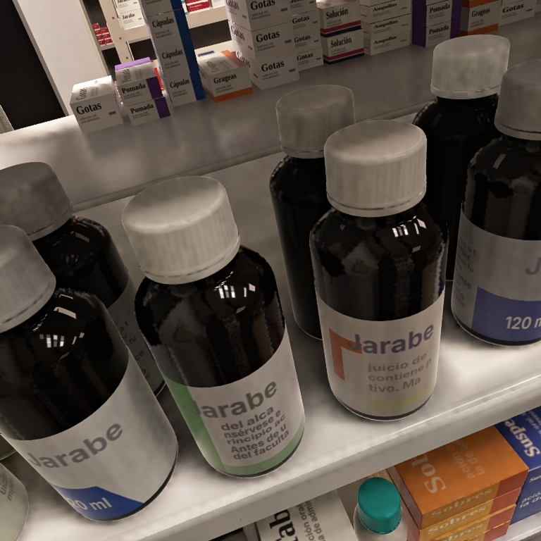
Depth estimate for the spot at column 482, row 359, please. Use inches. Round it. approximately 8 inches
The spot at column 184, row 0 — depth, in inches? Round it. approximately 49 inches
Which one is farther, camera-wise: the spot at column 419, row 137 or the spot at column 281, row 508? the spot at column 281, row 508
